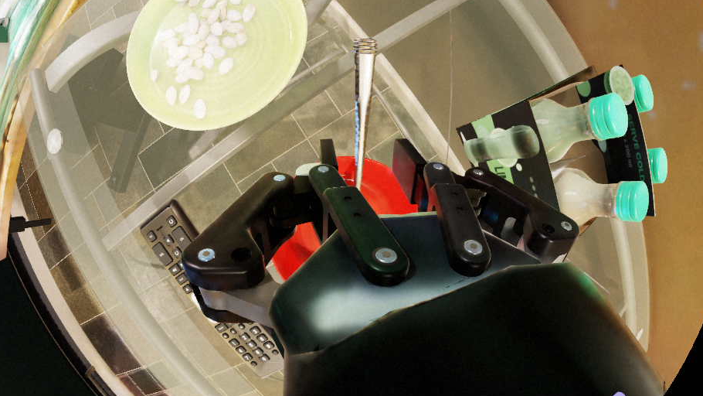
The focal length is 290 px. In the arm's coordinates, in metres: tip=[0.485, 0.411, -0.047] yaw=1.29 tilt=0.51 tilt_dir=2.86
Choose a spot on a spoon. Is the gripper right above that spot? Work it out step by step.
Spoon: pixel (364, 46)
Going straight down, the gripper lands at: (351, 158)
Gap right in the picture ≈ 0.007 m
Gap up in the picture ≈ 0.071 m
Picture right, in the arm's axes = (cos(yaw), sin(yaw)) = (cos(1.29), sin(1.29)) = (0.277, 0.961)
Picture up, in the arm's axes = (-sin(yaw), cos(yaw)) = (-0.961, 0.277)
Move = gap right * picture right + gap up * picture up = 0.007 * (0.277, 0.961) + 0.071 * (-0.961, 0.277) = (-0.066, 0.026) m
Goal = tip + move = (0.485, 0.411) + (-0.066, 0.026) = (0.419, 0.437) m
Length of the move = sqrt((-0.066)^2 + 0.026^2) = 0.071 m
Lined up (within 0.02 m)? 0.071 >= 0.02, so no
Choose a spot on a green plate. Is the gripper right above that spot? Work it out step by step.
Green plate: pixel (282, 8)
Going straight down, the gripper lands at: (351, 158)
Gap right in the picture ≈ -0.056 m
Gap up in the picture ≈ 0.155 m
Picture right, in the arm's axes = (cos(yaw), sin(yaw)) = (cos(1.29), sin(1.29)) = (0.277, 0.961)
Picture up, in the arm's axes = (-sin(yaw), cos(yaw)) = (-0.961, 0.277)
Move = gap right * picture right + gap up * picture up = -0.056 * (0.277, 0.961) + 0.155 * (-0.961, 0.277) = (-0.164, -0.011) m
Goal = tip + move = (0.485, 0.411) + (-0.164, -0.011) = (0.321, 0.400) m
Length of the move = sqrt((-0.164)^2 + (-0.011)^2) = 0.164 m
Lined up (within 0.02 m)? 0.164 >= 0.02, so no
